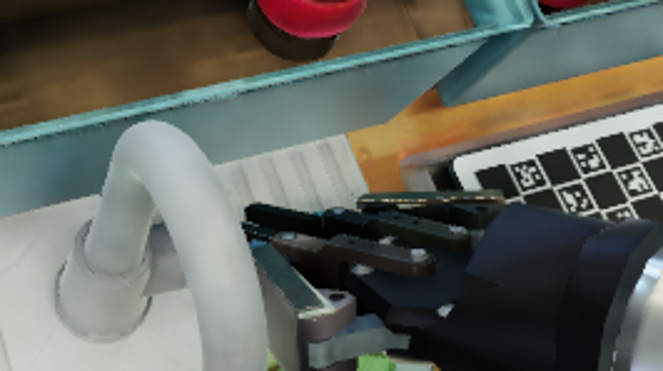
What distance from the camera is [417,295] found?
1.006 ft

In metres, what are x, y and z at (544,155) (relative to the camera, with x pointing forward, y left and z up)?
(0.520, -0.115, 0.017)

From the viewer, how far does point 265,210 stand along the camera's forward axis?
0.39 m

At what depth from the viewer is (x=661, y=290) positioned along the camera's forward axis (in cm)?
25.4

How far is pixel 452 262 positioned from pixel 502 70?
15.9 cm

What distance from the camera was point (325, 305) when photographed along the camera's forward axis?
0.29 m

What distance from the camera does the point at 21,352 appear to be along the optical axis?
0.43 meters

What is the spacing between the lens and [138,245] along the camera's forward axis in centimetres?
36.1

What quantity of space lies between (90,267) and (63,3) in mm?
115

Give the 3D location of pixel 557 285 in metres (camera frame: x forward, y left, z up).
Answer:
(0.279, -0.065, -0.029)

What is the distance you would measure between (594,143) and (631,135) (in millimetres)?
25

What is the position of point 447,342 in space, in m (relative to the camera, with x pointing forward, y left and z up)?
(0.294, -0.035, -0.049)

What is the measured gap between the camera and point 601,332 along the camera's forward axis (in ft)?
0.87

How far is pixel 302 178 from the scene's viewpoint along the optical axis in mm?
516

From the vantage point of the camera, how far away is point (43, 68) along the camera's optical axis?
37.9cm
